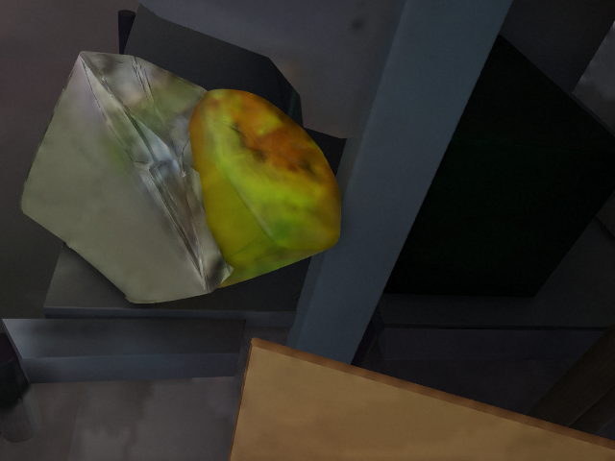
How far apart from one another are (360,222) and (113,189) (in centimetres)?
17.9

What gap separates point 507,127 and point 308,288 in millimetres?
213

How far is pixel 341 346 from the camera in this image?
46.1 centimetres

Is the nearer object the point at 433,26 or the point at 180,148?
the point at 433,26

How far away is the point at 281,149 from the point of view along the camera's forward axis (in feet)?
1.065

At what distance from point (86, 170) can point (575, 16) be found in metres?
0.624

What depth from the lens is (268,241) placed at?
1.022ft

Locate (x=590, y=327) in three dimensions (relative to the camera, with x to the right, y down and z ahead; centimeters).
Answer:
(29.8, 10.2, 52.8)

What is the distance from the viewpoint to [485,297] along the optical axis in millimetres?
527

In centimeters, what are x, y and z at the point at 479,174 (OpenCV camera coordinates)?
(14.0, -4.6, 40.9)

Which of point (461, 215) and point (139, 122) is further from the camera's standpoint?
point (461, 215)

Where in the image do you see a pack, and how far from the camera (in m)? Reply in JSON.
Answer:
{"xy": [138, 149], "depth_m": 0.329}

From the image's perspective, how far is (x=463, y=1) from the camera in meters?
0.269

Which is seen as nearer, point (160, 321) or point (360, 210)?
point (360, 210)

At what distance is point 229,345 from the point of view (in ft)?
1.383

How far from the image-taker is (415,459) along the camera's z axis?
0.569 feet

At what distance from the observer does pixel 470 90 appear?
0.305m

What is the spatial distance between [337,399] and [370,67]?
0.689ft
